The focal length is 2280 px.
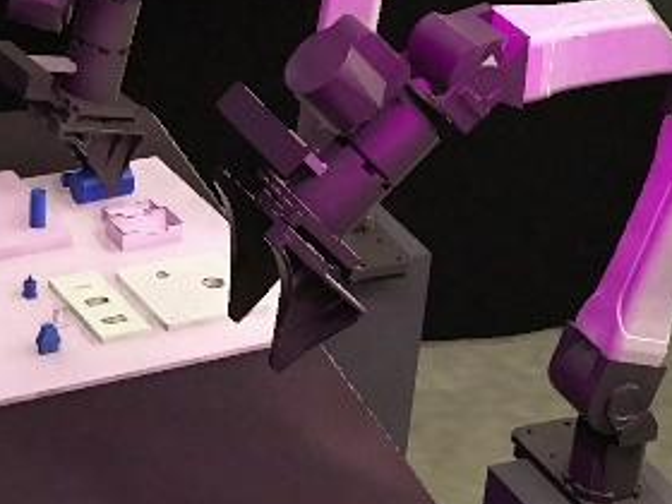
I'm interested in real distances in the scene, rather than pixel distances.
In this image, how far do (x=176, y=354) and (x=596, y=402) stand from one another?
0.422 meters

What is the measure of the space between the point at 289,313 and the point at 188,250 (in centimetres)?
61.0

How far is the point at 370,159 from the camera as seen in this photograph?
1.635 metres

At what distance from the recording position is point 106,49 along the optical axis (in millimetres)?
2211

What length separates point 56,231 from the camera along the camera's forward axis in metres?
2.221

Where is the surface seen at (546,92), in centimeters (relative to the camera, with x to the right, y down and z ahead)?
(15.3, -11.7, 166.7)

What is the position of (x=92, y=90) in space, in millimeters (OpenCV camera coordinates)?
(-236, -157, 2224)

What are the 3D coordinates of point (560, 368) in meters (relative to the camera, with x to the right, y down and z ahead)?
(0.184, 0.096, 1.869)

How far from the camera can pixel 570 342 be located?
1.866 metres

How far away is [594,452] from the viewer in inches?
74.16

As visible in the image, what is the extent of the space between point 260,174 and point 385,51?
0.128m

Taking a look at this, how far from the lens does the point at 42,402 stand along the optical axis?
198.2 centimetres

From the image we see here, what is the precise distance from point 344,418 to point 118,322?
237 mm

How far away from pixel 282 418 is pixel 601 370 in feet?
1.029

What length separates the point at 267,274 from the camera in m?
1.720

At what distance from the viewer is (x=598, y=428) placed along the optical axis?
6.067 ft

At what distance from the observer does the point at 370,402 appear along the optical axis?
7.720 ft
